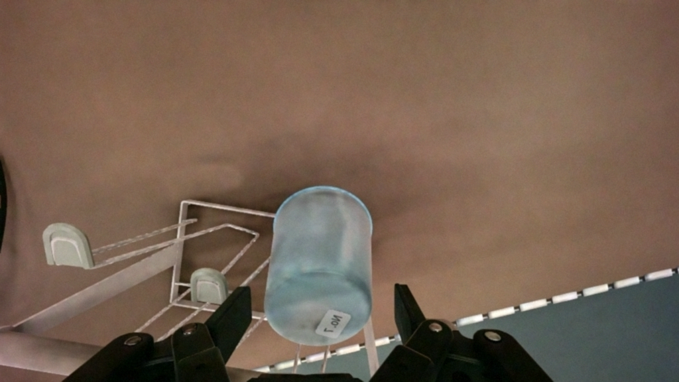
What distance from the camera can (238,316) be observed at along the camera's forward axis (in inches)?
4.93

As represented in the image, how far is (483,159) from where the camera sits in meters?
0.298

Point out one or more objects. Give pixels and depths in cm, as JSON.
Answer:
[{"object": "white cup rack", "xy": [78, 249], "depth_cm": 13.6}, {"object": "light blue cup", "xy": [339, 249], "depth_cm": 15.8}]

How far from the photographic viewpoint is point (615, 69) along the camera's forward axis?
288 millimetres

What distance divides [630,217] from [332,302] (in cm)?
38.8

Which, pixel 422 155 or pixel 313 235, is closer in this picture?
pixel 313 235

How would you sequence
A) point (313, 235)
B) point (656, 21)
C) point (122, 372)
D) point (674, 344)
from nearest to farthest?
point (122, 372) → point (313, 235) → point (656, 21) → point (674, 344)

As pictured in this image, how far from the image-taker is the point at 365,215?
8.56 inches

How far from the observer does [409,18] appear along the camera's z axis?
28.6 centimetres

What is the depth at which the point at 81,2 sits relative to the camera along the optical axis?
0.288 m

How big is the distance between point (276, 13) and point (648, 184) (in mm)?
483

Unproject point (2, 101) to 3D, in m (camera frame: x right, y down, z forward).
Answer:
(-0.401, -0.106, 0.298)

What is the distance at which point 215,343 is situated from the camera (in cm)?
10.5

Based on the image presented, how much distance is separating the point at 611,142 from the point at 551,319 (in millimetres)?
1133

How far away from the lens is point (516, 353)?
82 millimetres

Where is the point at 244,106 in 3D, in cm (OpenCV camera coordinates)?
(-11.2, -10.0, 29.6)

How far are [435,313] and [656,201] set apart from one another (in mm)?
295
